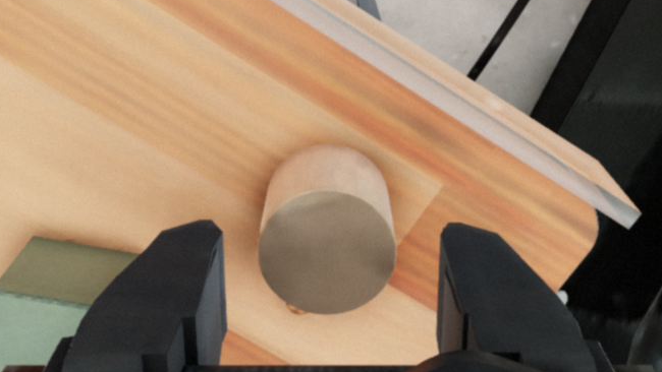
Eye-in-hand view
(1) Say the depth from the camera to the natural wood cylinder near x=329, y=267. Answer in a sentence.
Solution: From where the picture was taken, the natural wood cylinder near x=329, y=267 is about 18.3 cm away.
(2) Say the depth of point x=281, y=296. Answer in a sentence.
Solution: From where the picture was taken, point x=281, y=296 is about 18.5 cm away.
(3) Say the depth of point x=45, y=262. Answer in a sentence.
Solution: From where the picture was taken, point x=45, y=262 is about 20.0 cm away.
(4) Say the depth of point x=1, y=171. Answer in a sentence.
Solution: From where the picture was taken, point x=1, y=171 is about 20.6 cm away.
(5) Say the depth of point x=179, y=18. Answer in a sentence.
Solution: From where the picture was taken, point x=179, y=18 is about 19.3 cm away.
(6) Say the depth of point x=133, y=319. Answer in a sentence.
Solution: From where the picture was taken, point x=133, y=319 is about 13.4 cm away.
